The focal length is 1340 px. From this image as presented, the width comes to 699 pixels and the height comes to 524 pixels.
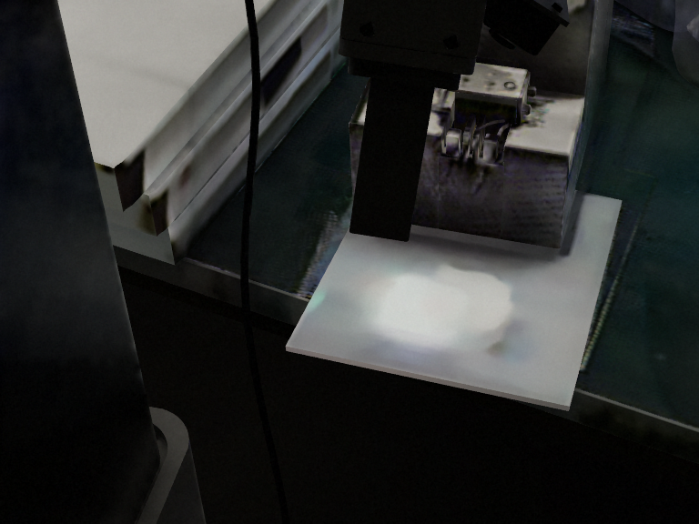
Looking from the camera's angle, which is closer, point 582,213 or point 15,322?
point 15,322

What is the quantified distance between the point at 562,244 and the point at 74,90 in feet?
1.530

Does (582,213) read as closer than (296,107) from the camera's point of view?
Yes

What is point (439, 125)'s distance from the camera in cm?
74.4

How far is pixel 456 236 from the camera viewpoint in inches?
31.12

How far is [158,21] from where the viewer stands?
2.604 feet

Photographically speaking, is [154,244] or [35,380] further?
[154,244]

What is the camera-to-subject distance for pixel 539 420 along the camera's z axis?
2.430ft

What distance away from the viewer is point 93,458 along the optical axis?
1.361 ft

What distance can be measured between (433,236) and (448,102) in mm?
82

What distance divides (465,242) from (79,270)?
0.429m

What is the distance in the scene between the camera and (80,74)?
0.759 metres

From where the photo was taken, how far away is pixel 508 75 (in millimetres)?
742

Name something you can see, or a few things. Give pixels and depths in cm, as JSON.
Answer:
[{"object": "black cord", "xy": [260, 396], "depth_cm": 79.9}]

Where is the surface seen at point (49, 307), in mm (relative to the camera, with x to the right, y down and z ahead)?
(-82, 13, 367)

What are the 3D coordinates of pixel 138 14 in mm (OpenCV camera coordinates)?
(-126, -148, 800)

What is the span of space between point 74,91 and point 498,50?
16.86 inches

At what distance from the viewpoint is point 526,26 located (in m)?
0.483
